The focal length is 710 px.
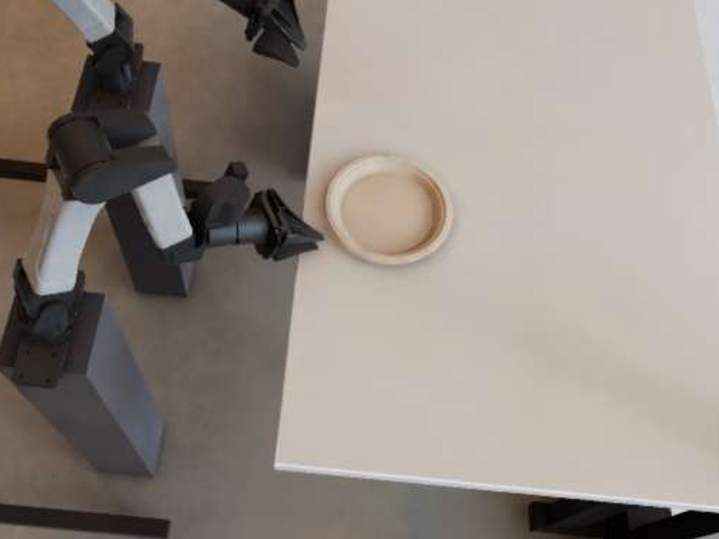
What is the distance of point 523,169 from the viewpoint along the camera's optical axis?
136.0 centimetres

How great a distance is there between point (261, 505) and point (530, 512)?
672mm

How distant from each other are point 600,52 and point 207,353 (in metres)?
1.19

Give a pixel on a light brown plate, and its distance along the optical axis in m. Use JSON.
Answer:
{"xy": [409, 208], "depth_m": 1.286}

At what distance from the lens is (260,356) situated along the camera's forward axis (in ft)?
6.28

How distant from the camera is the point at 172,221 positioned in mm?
997

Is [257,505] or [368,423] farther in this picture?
[257,505]

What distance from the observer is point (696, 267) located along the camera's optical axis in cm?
130.1

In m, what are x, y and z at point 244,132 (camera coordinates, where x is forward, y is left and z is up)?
(2.262, 0.363, 0.430)

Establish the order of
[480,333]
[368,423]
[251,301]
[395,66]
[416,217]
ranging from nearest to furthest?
[368,423]
[480,333]
[416,217]
[395,66]
[251,301]

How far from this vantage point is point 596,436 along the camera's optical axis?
1125 millimetres

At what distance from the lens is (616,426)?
44.77 inches

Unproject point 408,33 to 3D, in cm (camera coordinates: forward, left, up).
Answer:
(149.2, -9.8, 47.9)

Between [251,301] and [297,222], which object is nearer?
[297,222]

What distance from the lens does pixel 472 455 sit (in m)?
1.09

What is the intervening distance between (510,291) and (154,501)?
103.6 centimetres

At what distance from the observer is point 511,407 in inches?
44.52

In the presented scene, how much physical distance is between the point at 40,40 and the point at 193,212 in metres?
1.64
